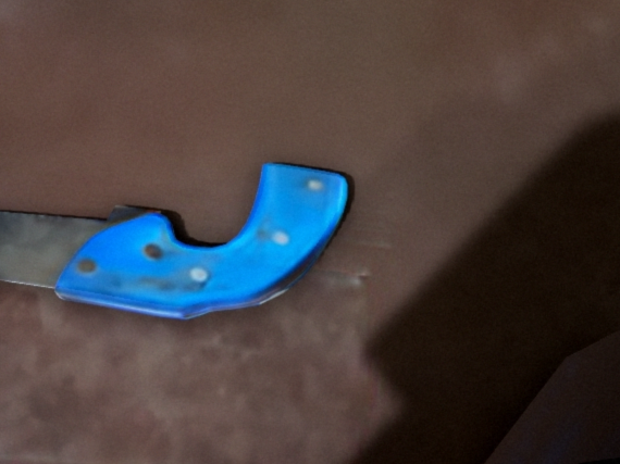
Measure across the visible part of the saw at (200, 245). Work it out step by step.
Real span ≈ 17.2 cm
Opposite edges: (2, 280), (339, 221)
Span in the image = √((339 - 2)² + (280 - 221)²) = 342 px
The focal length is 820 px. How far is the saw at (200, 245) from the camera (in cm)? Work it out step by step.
Depth = focal length · real span / span in the image = 820 · 17.2 / 342 = 41.2 cm
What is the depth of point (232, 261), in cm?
41.6
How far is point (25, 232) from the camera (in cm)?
42.0
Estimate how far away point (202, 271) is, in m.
0.41
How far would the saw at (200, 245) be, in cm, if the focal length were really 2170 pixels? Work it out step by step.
Depth = focal length · real span / span in the image = 2170 · 17.2 / 342 = 109.1 cm
